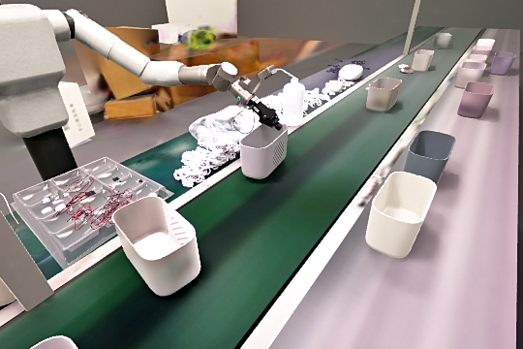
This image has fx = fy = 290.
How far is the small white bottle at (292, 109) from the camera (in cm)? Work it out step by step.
Physical size ≈ 17.9 cm
Edge pixels: (291, 125), (294, 84)
Size in pixels = √((294 - 291)² + (125 - 84)²) = 41 px
Depth = focal length · physical size / size in pixels = 290 · 17.9 / 41 = 126.6 cm
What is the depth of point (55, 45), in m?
0.946
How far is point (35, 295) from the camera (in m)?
0.583
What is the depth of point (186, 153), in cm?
99.1
